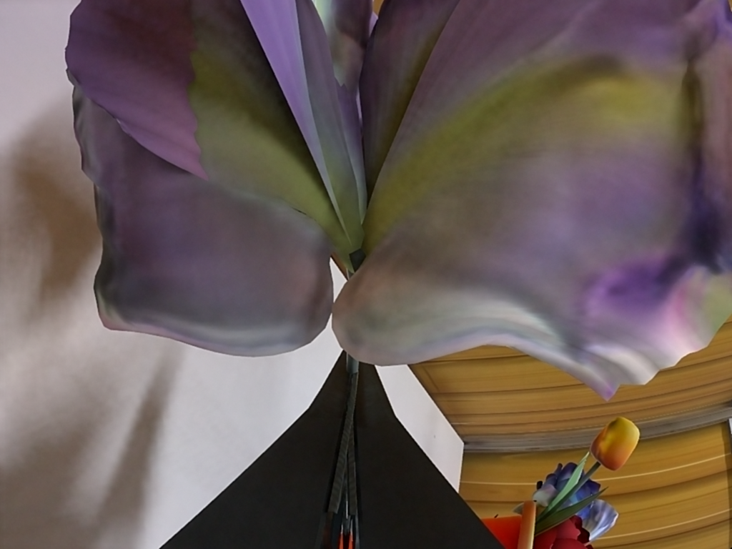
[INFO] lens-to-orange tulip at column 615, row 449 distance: 7.3 inches
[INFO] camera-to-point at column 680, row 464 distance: 17.8 inches
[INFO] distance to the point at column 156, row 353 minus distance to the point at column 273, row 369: -2.9 inches
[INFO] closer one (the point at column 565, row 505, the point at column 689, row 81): the point at column 689, row 81
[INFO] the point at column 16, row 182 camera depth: 3.3 inches
